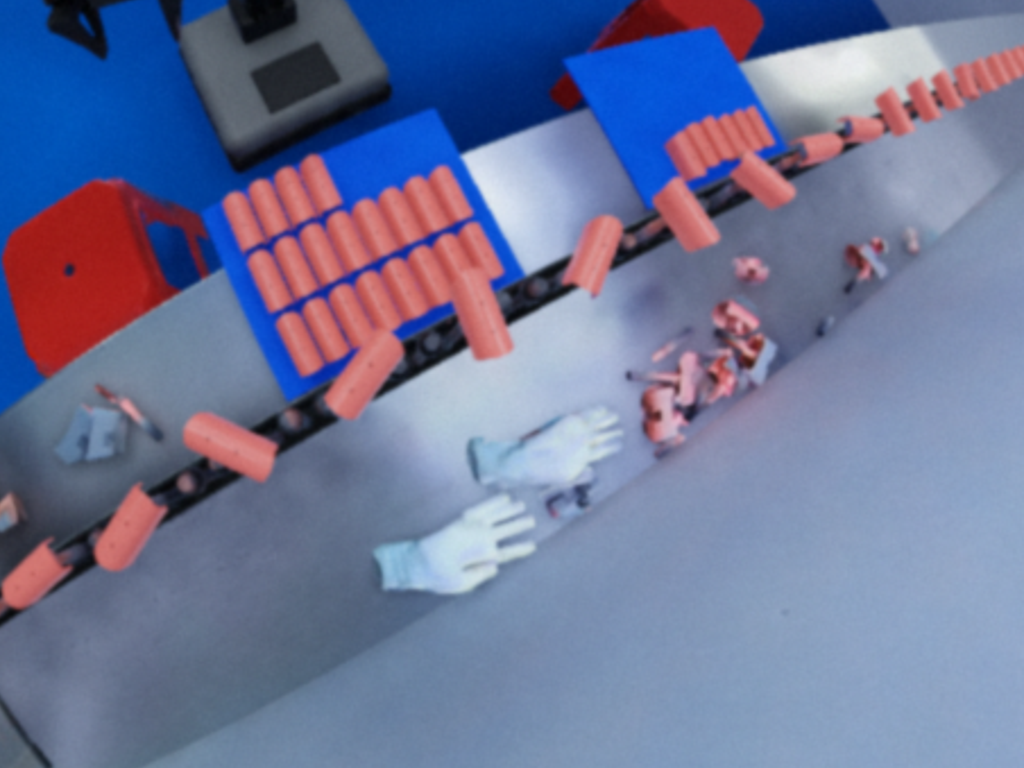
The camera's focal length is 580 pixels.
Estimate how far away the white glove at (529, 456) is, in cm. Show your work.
True size ≈ 20.0 cm
Edges: (471, 473), (622, 431)
Size in pixels = sqrt((622 - 471)^2 + (473 - 431)^2) = 157 px
Depth = focal length * true size / size in pixels = 580 * 20.0 / 157 = 73.9 cm
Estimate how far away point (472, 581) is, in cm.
64.8
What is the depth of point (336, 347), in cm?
62.5
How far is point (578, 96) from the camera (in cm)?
162.6
